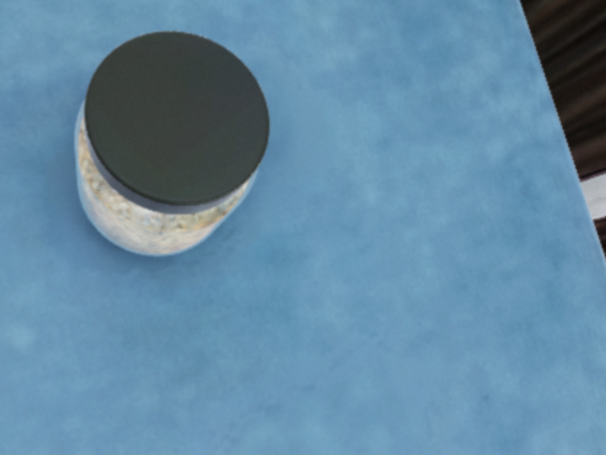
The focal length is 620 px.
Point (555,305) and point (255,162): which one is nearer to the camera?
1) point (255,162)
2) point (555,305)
1
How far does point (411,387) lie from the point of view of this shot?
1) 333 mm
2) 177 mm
1
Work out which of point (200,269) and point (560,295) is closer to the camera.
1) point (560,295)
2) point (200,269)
2
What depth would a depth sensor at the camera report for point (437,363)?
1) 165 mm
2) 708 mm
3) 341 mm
3
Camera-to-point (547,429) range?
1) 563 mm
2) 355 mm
2
